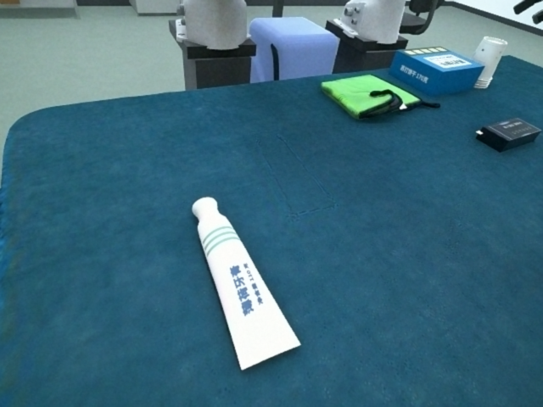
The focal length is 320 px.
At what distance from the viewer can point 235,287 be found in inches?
11.52

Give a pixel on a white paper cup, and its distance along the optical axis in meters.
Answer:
(483,53), 0.758 meters

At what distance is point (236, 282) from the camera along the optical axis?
0.295 meters

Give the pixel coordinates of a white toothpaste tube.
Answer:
(250, 311)

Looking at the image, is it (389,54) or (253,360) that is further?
(389,54)

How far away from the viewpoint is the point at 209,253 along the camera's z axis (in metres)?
0.317

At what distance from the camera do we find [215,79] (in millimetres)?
780

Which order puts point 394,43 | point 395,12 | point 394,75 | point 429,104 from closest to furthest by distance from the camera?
point 429,104 < point 394,75 < point 395,12 < point 394,43

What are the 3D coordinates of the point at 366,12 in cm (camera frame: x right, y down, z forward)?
(26.8, -53.7, 88.7)

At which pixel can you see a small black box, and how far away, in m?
[507, 141], 0.554 m

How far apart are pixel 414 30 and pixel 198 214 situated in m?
2.706

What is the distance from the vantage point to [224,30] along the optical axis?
72.0 centimetres

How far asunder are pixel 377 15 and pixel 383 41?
2.73 inches

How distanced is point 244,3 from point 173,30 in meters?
0.200

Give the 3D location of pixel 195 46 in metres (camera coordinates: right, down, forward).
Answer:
(-0.173, -0.359, 0.721)

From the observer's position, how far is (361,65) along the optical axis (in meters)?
0.945

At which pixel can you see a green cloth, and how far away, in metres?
(372, 103), 0.591 metres

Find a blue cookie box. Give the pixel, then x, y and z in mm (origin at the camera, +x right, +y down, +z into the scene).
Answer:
[422, 70], at (345, -302, 720)

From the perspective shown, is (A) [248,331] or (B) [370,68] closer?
(A) [248,331]

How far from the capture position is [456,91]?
0.758 meters

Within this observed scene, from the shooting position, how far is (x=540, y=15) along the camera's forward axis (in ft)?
2.229

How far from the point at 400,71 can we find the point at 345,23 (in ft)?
1.113
